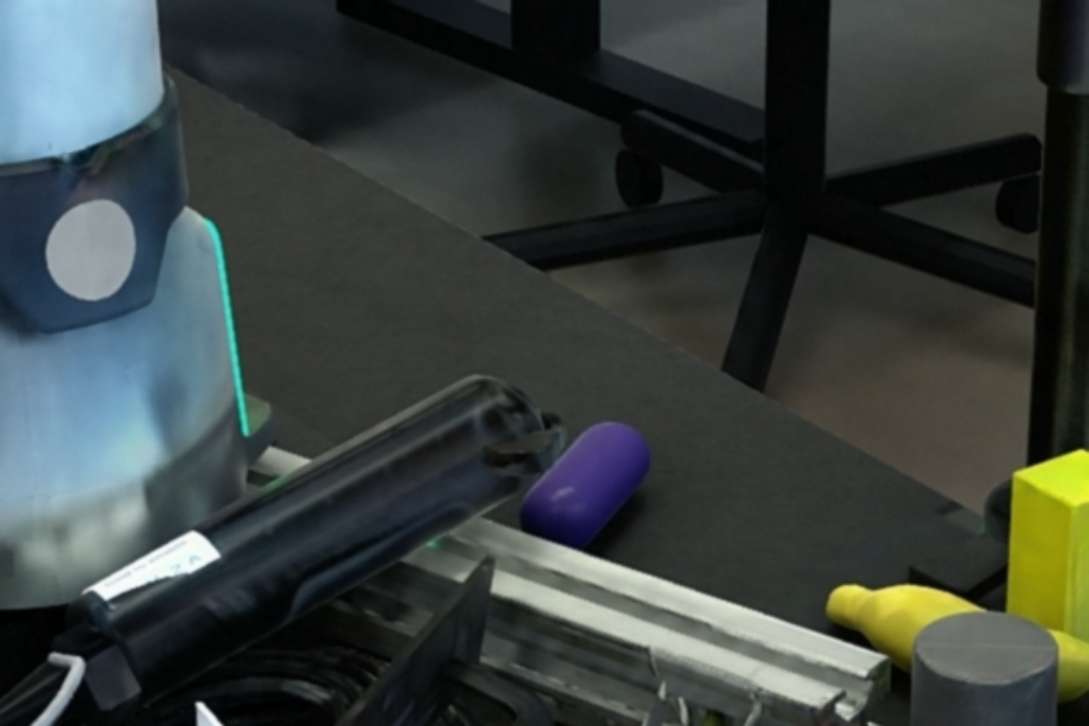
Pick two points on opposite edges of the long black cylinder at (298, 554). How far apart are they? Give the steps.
Real span ≈ 4.1 cm
Endpoints: (260, 488), (325, 601)
Apparent span = sqrt((325 - 260)^2 + (601 - 488)^2) = 130 px
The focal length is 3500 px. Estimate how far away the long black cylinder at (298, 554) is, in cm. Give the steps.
Depth = focal length * real span / apparent span = 3500 * 4.1 / 130 = 110.4 cm
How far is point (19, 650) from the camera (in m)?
1.103
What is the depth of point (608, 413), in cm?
133.2
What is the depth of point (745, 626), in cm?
107.8
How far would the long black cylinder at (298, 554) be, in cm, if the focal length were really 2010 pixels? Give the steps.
Depth = focal length * real span / apparent span = 2010 * 4.1 / 130 = 63.4 cm
